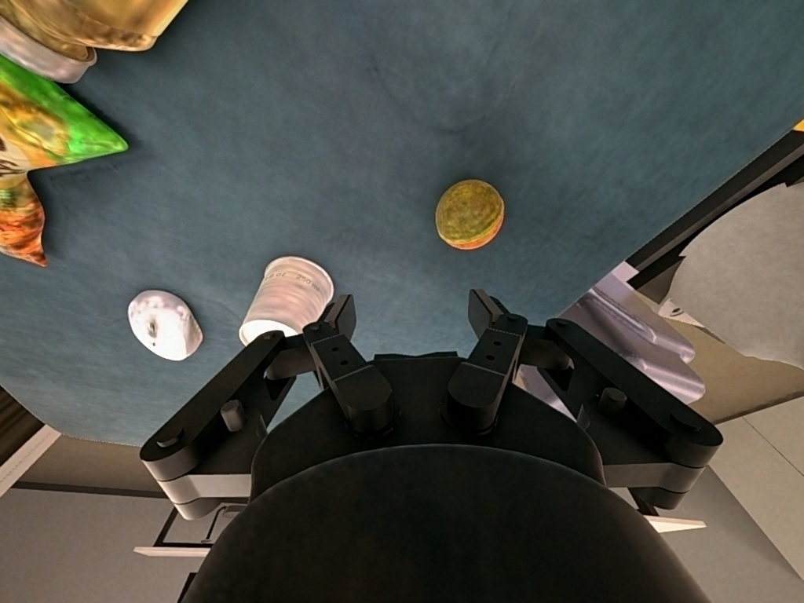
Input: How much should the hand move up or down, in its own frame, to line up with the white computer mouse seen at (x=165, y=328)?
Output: 76mm down.
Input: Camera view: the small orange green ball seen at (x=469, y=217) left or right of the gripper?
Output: Right.
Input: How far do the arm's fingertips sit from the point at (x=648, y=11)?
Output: About 225mm.
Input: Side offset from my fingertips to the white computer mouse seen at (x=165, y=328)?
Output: 276mm to the left.
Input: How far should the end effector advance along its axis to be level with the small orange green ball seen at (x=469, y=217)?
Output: About 43mm.
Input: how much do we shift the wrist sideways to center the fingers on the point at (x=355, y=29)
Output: 35mm to the left.
